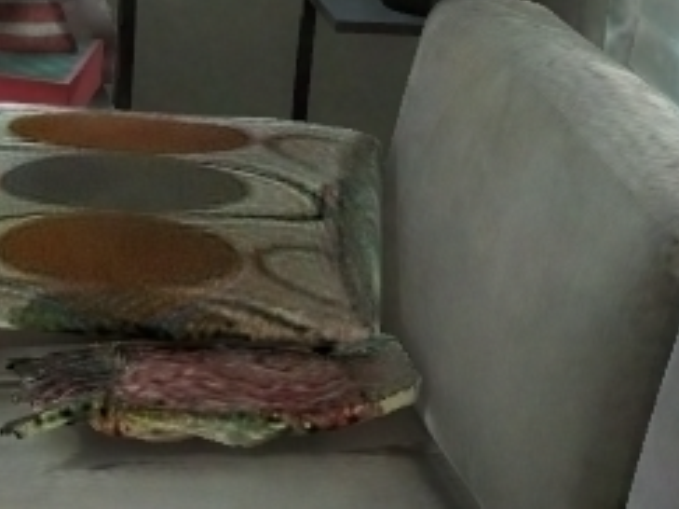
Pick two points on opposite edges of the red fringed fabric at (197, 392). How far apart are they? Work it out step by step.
Physical size ≈ 39.0 cm
Opposite edges: (11, 397), (418, 387)
Size in the image = √((418 − 11)² + (397 − 387)²) = 407 px
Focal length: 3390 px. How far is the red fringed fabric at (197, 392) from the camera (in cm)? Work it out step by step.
Distance from the camera = focal length × physical size ÷ size in the image = 3390 × 39.0 ÷ 407 = 324.8 cm
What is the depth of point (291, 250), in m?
3.36
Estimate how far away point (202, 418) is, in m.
3.19
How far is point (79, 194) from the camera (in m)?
3.40
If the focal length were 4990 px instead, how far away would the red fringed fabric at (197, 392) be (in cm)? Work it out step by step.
Distance from the camera = focal length × physical size ÷ size in the image = 4990 × 39.0 ÷ 407 = 478.2 cm
